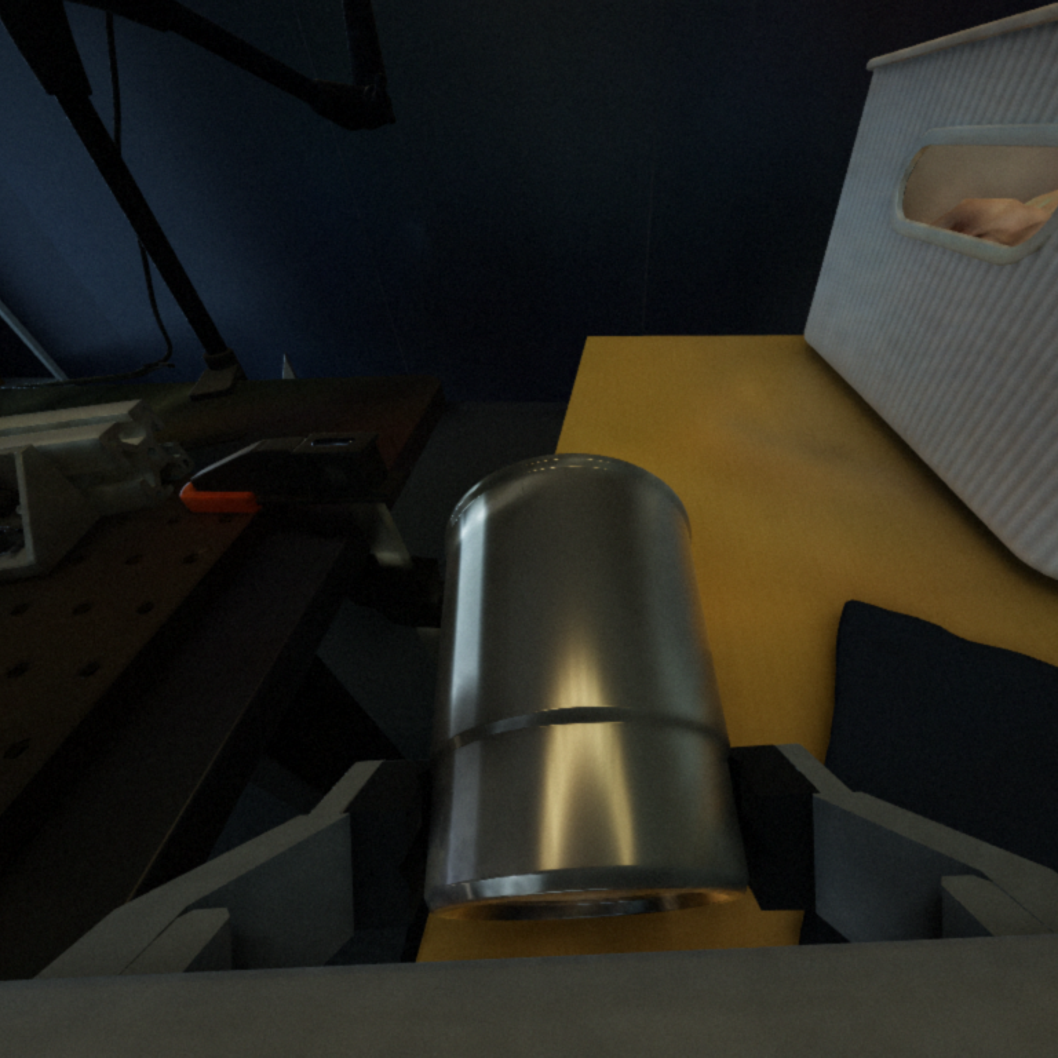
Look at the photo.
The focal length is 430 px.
how wide would u say the metal container is
Reply in plain English.
Measured across, the metal container comes to 4.8 cm.
What depth does the camera see the metal container at? Reply in plain English.
The metal container is at a depth of 5.4 cm.
How long is it, the metal container? Reply in plain English.
The physical length of the metal container comes to roughly 8.8 cm.
